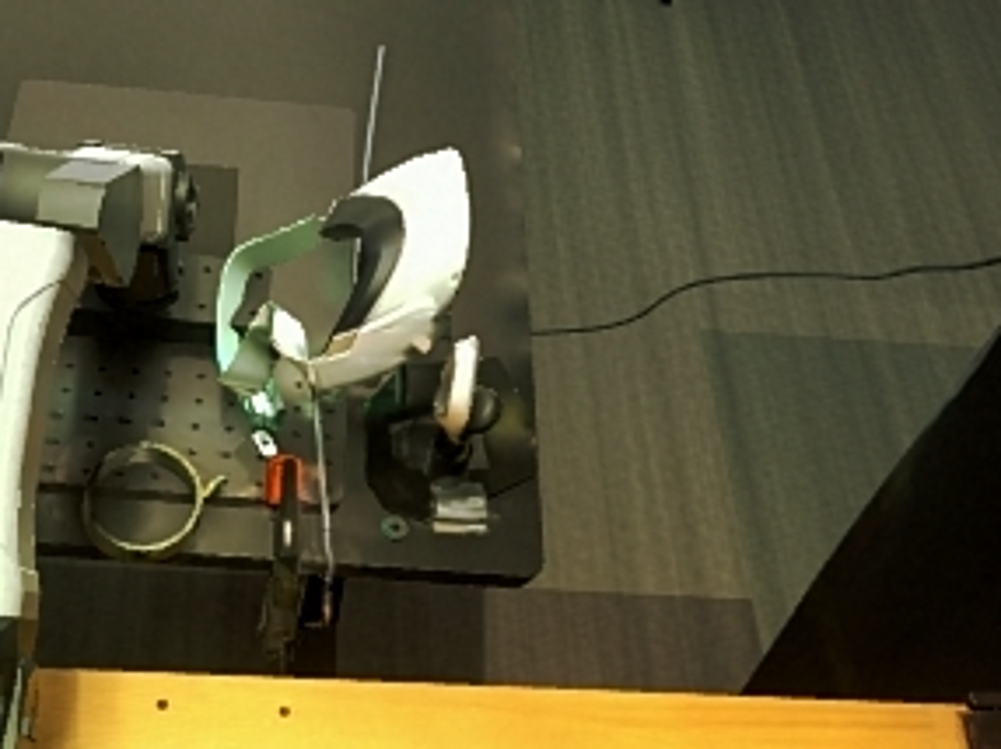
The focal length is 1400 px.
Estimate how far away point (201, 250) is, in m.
1.134
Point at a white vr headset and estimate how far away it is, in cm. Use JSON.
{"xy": [418, 288], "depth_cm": 89.0}
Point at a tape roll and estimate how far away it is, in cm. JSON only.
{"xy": [141, 554], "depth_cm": 99.8}
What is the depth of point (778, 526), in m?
2.163
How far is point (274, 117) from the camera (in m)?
1.279
